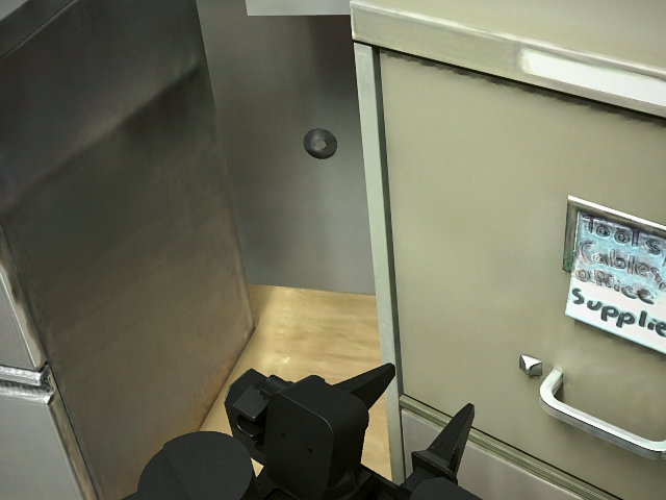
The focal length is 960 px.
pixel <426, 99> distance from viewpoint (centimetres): 58.1
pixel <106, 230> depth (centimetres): 105.2
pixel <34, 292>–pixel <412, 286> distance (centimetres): 43.2
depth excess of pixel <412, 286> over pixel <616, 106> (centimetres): 19.0
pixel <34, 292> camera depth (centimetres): 93.8
